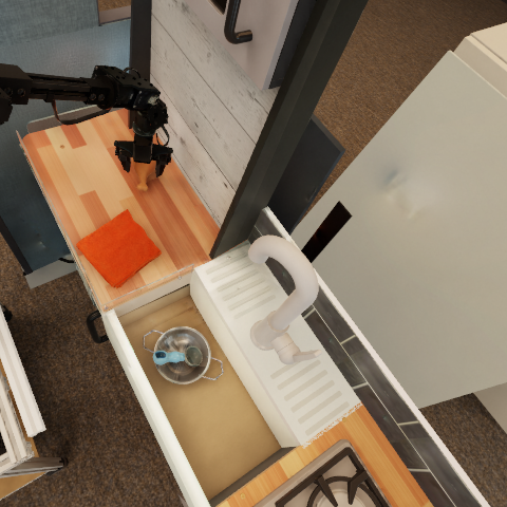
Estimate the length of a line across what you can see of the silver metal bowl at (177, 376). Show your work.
Physical size: about 9.9 cm
Opposite edges: (179, 326), (186, 384)
Size in the image = sqrt((186 - 179)^2 + (384 - 326)^2) = 58 px
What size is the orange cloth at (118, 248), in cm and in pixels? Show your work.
Physical size: about 10.8 cm
Opposite edges: (94, 268), (143, 229)
Size in the image = sqrt((143 - 94)^2 + (268 - 229)^2) = 63 px
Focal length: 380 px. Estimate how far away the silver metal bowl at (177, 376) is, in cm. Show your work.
Distance = focal length * physical size / size in the image = 380 * 9.9 / 58 = 64.9 cm
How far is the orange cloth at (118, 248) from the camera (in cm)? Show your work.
Distance = focal length * physical size / size in the image = 380 * 10.8 / 63 = 65.1 cm
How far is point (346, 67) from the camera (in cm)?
191.4
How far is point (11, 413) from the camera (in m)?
0.507
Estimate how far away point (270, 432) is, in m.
0.633
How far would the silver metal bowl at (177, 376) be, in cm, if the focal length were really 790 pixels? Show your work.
Distance = focal length * physical size / size in the image = 790 * 9.9 / 58 = 134.8 cm
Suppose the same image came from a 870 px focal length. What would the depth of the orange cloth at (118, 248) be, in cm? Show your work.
Distance = focal length * physical size / size in the image = 870 * 10.8 / 63 = 149.1 cm
